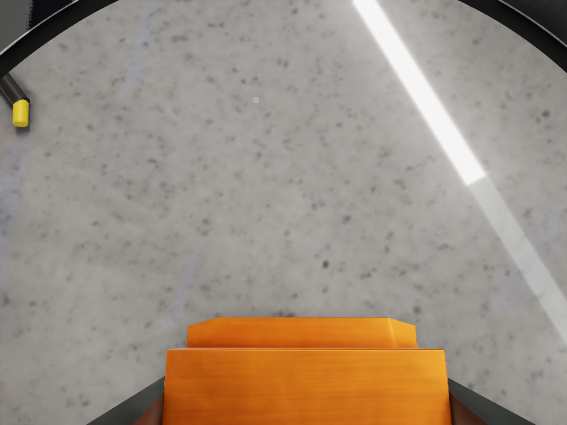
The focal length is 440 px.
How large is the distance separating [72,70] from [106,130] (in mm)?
29

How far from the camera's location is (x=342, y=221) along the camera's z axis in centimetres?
16.0

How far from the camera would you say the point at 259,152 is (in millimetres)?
164

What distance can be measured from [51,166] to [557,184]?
189 mm

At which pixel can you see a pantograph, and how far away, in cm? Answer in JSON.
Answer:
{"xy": [8, 85], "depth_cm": 16.3}

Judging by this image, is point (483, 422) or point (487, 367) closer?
point (483, 422)

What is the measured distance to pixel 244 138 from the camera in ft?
0.543

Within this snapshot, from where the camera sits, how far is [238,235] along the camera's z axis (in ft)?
0.522

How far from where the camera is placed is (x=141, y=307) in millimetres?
155

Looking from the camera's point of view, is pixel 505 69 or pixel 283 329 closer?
pixel 283 329

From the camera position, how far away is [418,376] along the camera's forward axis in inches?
3.63

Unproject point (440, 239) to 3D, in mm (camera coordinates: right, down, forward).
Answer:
(57, 10, 158)

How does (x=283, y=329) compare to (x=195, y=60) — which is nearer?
(x=283, y=329)

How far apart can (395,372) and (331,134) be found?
97 millimetres

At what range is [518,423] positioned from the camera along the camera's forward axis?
0.078 m

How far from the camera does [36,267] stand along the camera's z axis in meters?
0.158

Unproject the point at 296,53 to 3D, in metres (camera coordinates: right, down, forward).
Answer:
(0.005, -0.062, 0.171)

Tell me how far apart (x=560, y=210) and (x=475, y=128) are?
0.043 metres
